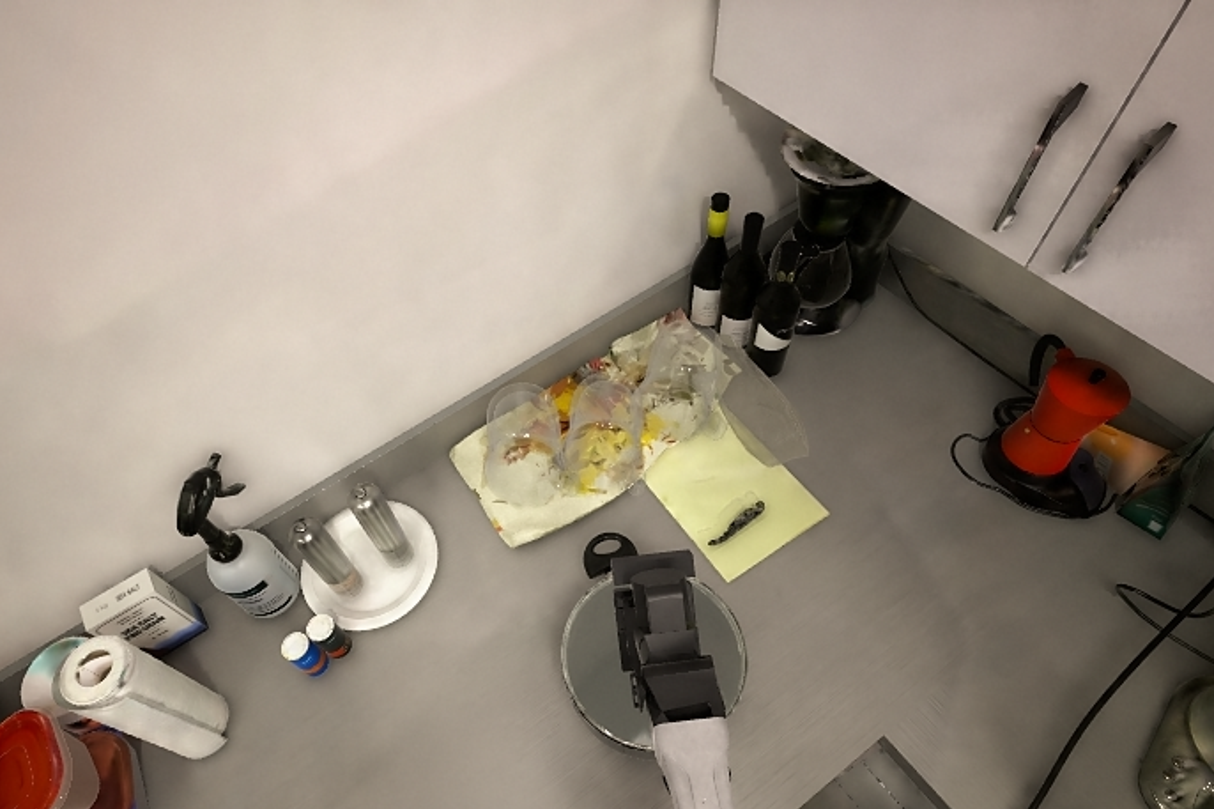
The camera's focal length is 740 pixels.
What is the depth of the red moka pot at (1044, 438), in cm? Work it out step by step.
Actual size ≈ 19.2 cm
Edge pixels: (1025, 470), (1090, 359)
Size in the image = √((1090 - 1025)² + (470 - 359)²) = 129 px
Distance = focal length · actual size / size in the image = 740 · 19.2 / 129 = 110.1 cm
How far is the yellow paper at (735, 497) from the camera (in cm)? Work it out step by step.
Actual size ≈ 23.8 cm
Edge pixels: (689, 441), (778, 548)
Size in the image = √((778 - 689)² + (548 - 441)²) = 139 px
Distance = focal length · actual size / size in the image = 740 · 23.8 / 139 = 126.7 cm
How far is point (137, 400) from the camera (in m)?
0.91
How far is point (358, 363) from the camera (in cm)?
108.5
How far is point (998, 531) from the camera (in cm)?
115.9
